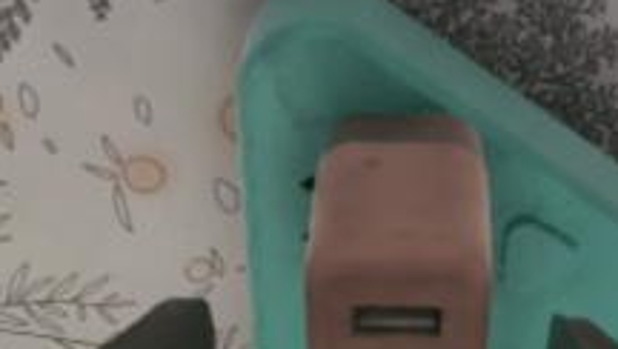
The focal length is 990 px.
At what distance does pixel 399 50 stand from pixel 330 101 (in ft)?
0.050

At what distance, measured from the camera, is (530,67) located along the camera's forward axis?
0.678ft

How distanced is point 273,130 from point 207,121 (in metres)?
0.035

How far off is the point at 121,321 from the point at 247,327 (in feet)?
0.094

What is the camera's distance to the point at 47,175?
0.674 ft

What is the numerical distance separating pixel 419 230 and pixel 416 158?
0.067 ft

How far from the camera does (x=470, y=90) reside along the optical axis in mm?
179

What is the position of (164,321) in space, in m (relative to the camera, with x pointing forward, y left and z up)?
(0.129, 0.019, -0.019)

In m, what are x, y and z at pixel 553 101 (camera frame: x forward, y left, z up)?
(0.211, -0.053, 0.016)

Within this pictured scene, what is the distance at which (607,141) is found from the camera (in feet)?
0.712

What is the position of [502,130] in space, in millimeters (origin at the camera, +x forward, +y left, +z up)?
(173, -34, 8)

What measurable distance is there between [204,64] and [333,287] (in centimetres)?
8.0

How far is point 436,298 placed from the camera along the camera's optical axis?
131 millimetres

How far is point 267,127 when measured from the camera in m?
0.172

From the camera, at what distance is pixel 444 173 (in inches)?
5.78

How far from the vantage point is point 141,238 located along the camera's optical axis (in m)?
0.215

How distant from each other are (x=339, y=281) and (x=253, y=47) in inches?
2.17

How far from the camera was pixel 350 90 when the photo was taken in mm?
168
